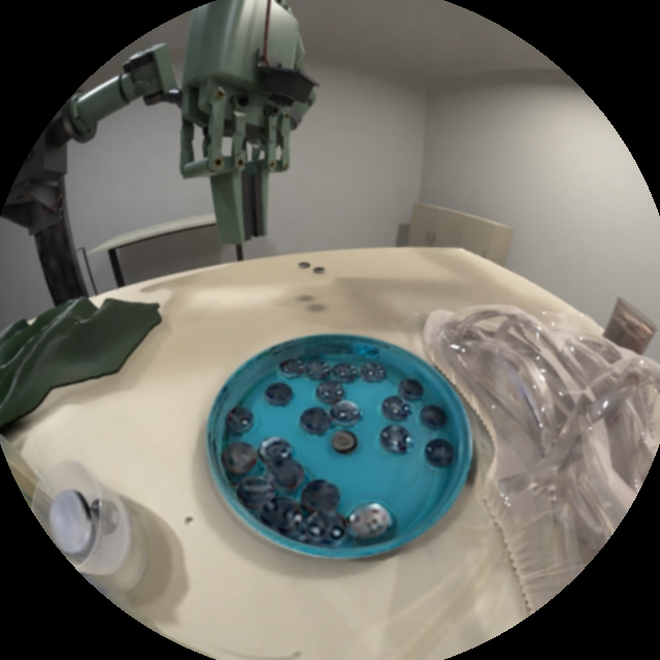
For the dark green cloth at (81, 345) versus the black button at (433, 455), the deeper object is the dark green cloth.
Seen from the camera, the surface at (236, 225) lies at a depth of 144 mm.
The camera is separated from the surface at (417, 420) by 96 mm.
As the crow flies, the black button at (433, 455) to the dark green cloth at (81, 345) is 234 mm.
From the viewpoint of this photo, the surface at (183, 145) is 100 mm away.
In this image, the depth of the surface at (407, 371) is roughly 118 mm.
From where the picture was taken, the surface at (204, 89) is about 72 mm away.
